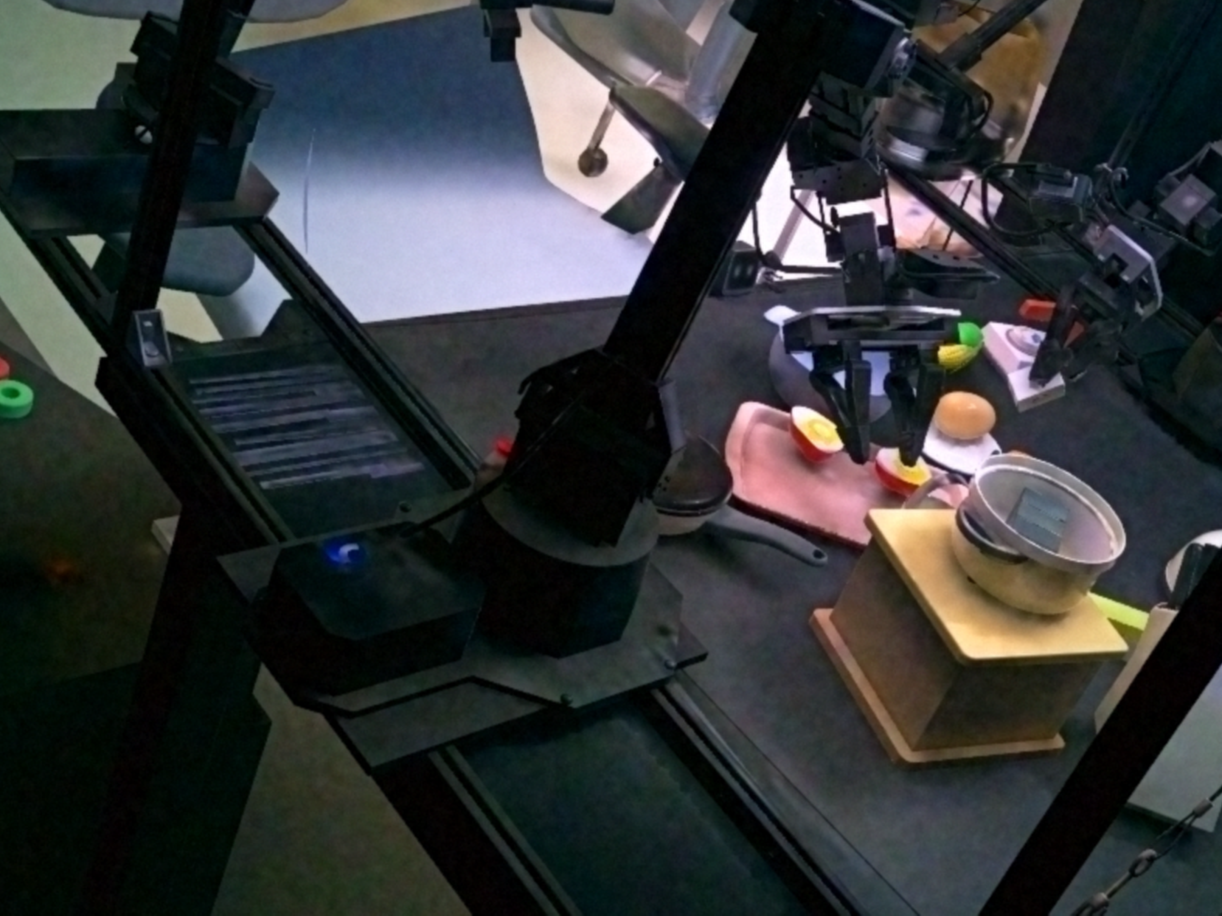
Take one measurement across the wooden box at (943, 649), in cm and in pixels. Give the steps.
True size: about 18.6 cm
Edges: (844, 586), (1061, 724)
Size in the image = sqrt((1061 - 844)^2 + (724 - 586)^2) = 257 px
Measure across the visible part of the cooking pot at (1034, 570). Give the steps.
True size: about 10.7 cm
Edges: (962, 500), (1103, 571)
Size in the image = sqrt((1103 - 962)^2 + (571 - 500)^2) = 158 px
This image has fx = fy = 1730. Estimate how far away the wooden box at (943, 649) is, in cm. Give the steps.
Distance from the camera = focal length * true size / size in the image = 1730 * 18.6 / 257 = 125.2 cm
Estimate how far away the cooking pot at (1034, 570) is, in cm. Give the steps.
Distance from the camera = focal length * true size / size in the image = 1730 * 10.7 / 158 = 117.2 cm
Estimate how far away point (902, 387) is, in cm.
136.6
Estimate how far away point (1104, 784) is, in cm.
68.3
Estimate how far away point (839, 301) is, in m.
1.73
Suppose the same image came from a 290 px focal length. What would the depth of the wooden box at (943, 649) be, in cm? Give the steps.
Distance from the camera = focal length * true size / size in the image = 290 * 18.6 / 257 = 21.0 cm
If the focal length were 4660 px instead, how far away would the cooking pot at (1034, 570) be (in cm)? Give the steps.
Distance from the camera = focal length * true size / size in the image = 4660 * 10.7 / 158 = 315.6 cm
